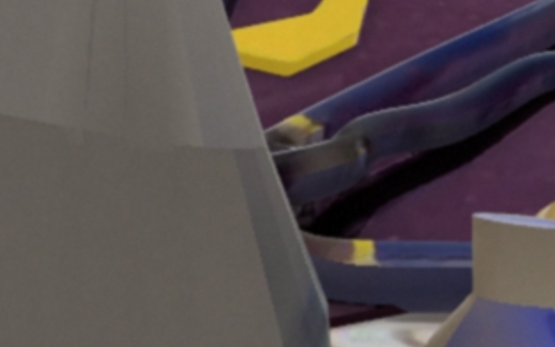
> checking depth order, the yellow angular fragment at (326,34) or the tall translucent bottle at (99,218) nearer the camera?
The tall translucent bottle
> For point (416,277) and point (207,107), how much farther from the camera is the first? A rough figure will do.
21 centimetres
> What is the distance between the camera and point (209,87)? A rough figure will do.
32 centimetres
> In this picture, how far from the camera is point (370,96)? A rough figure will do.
60 centimetres
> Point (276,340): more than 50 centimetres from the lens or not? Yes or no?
No
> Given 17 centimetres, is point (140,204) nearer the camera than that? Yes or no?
No
